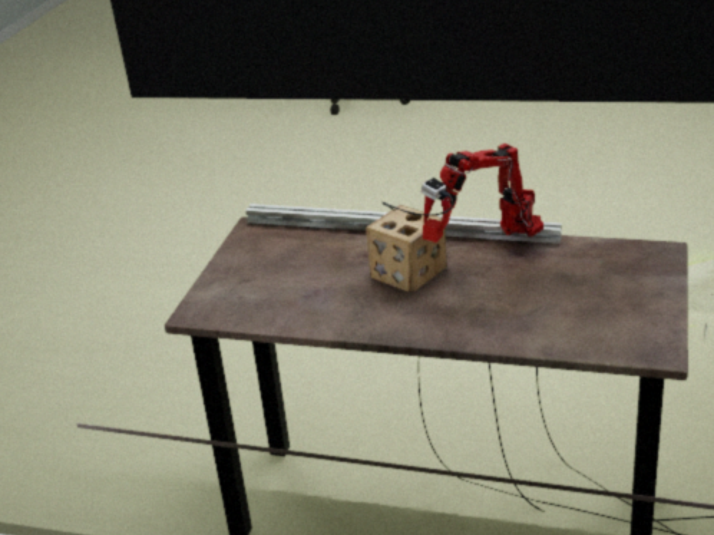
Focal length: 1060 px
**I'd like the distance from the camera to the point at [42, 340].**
3.9 m.

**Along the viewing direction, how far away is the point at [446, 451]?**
3.2 m.

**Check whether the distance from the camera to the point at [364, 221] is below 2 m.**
No.

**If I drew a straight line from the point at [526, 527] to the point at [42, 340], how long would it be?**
1.9 m.

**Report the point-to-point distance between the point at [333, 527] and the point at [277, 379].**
0.4 m.

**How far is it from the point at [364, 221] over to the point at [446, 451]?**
0.8 m.

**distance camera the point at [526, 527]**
2.9 m.

